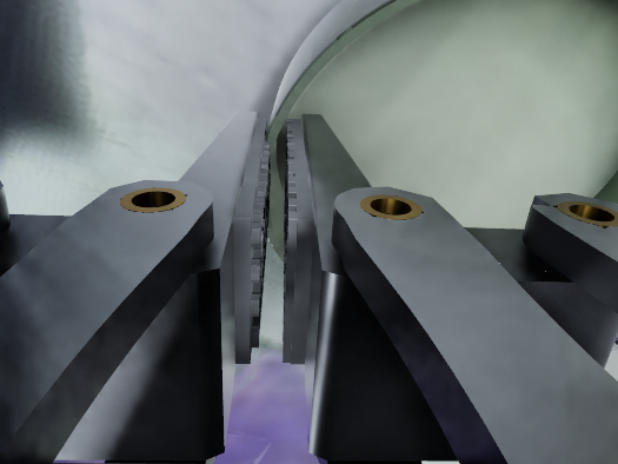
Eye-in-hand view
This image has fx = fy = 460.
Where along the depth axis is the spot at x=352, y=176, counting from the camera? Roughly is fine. approximately 0.07 m
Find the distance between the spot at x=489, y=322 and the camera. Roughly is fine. approximately 0.03 m
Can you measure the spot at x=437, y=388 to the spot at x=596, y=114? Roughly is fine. approximately 0.11 m
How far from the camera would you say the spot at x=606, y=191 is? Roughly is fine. approximately 0.13 m
